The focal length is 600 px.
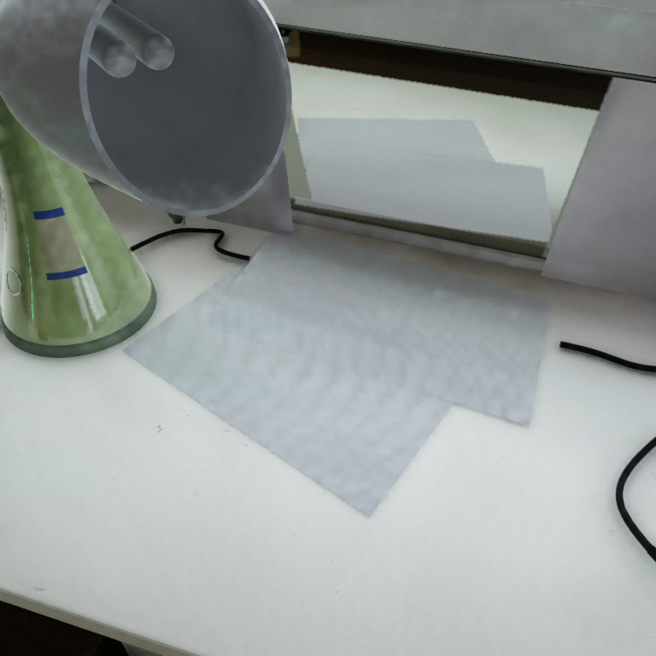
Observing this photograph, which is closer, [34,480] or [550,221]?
[34,480]

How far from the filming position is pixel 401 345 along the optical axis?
0.54 m

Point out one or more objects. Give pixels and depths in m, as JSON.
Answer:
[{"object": "paper sheet", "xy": [374, 316], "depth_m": 0.570}]

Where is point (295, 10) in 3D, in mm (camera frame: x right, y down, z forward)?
(-29, -276, 526)

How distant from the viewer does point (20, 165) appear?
0.44 meters

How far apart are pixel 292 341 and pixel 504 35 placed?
310 millimetres

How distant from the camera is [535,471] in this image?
458 mm

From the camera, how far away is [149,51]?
20.7 cm

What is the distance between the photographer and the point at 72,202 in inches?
18.65

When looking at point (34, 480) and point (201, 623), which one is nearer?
point (201, 623)

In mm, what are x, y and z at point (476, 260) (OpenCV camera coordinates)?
(157, -71, 642)

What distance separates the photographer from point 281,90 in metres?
0.21

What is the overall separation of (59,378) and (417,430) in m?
0.30

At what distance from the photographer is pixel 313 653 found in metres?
0.36

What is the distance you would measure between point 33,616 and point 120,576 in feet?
0.94

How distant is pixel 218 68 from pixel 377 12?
324 millimetres

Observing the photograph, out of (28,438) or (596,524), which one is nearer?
(596,524)

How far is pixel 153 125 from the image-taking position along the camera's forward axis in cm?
23.9
